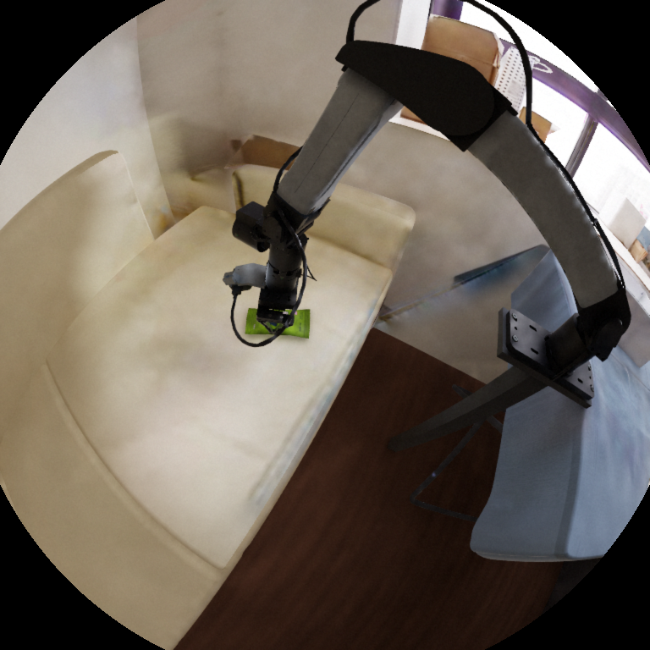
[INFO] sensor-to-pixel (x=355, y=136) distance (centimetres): 18.7
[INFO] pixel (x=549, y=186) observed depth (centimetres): 12.0
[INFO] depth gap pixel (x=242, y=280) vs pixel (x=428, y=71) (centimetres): 32.8
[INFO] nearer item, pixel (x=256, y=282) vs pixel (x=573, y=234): pixel (x=573, y=234)
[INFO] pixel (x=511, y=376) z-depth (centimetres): 31.6
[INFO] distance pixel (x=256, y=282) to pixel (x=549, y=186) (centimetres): 43.1
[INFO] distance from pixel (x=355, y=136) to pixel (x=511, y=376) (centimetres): 39.5
